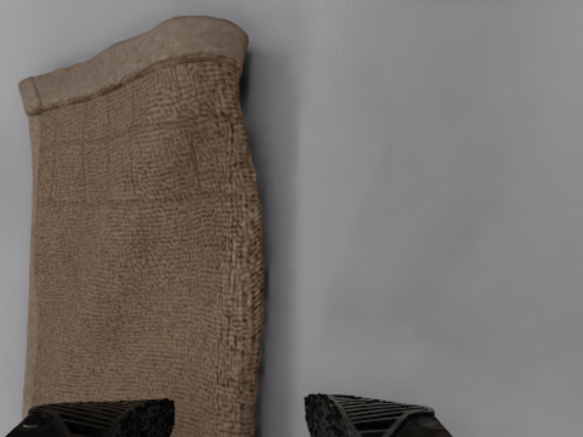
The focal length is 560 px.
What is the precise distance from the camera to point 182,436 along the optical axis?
0.245 m

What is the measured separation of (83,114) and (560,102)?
216mm

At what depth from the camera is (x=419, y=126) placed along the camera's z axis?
0.198 metres

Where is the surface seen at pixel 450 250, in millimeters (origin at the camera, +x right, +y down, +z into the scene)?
(53, 11, 192)

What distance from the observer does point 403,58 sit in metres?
0.201

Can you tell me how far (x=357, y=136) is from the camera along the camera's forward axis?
8.29 inches

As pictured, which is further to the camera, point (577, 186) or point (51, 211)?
point (51, 211)

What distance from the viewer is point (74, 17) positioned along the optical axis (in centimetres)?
30.5

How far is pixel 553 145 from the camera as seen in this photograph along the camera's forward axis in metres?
0.175

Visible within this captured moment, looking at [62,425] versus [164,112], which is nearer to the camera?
[62,425]

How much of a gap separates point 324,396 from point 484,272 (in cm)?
6.7

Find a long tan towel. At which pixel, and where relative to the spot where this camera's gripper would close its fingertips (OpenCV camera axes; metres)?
[185, 290], offset (-0.029, -0.031, 0.051)

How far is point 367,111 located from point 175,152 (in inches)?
3.14

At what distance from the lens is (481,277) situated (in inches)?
7.36

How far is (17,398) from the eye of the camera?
1.115 ft

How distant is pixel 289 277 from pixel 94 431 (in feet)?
0.361

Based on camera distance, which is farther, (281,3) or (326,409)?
(281,3)

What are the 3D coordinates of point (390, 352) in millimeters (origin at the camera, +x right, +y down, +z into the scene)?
(35, 48, 204)
